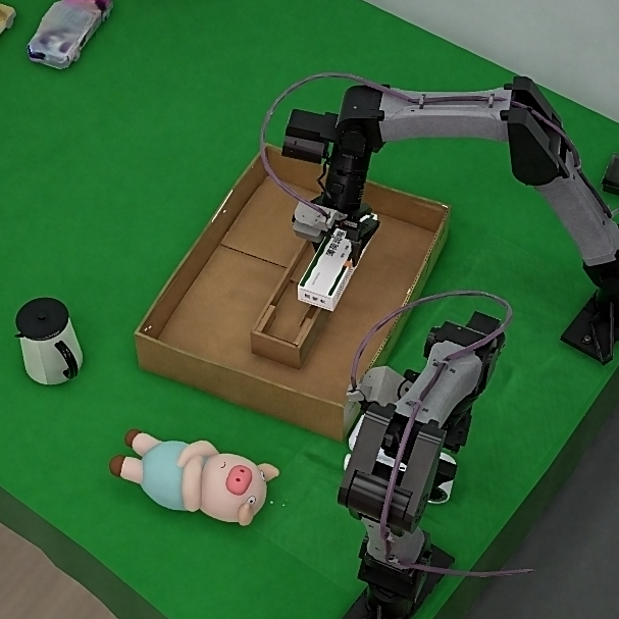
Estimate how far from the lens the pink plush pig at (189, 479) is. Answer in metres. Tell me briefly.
About 1.95m from the camera.
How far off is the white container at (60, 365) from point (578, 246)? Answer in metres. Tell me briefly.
About 0.79m.
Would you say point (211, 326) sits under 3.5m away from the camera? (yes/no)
Yes.
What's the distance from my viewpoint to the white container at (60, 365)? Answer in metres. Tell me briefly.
Looks like 2.13m.
